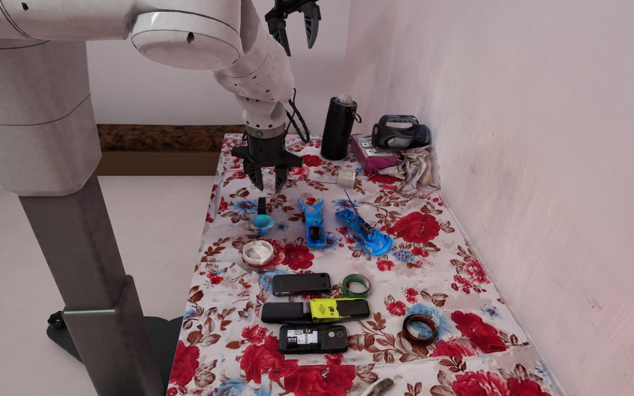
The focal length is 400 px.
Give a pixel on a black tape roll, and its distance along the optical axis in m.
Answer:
(433, 338), 0.640 m

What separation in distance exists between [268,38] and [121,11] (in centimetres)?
20.3

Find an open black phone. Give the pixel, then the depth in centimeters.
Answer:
(325, 336), 64.2 centimeters

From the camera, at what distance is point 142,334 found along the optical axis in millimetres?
1005

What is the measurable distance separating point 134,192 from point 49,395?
1.225 meters

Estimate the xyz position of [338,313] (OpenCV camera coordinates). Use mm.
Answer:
(36, 195, 673)

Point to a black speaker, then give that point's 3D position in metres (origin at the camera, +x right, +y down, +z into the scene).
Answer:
(345, 112), at (0.078, -0.230, 1.071)

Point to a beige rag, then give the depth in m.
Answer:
(414,160), 1.067 m

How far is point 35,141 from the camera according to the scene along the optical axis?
594 mm

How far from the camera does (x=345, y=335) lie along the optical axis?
0.645 m

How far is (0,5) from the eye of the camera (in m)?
0.335

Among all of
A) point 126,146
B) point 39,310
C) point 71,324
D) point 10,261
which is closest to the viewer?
point 71,324

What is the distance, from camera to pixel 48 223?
71.5 cm

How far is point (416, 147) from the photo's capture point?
1.093m

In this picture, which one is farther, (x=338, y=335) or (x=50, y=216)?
(x=50, y=216)

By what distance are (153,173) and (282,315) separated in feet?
6.771

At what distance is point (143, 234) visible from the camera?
79.49 inches

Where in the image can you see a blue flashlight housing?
[377, 248]

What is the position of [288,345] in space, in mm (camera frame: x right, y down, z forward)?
(-45, 231, 624)

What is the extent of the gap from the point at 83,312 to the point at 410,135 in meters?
0.890

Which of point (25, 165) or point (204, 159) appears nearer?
point (25, 165)

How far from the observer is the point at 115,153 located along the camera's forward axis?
2.376m
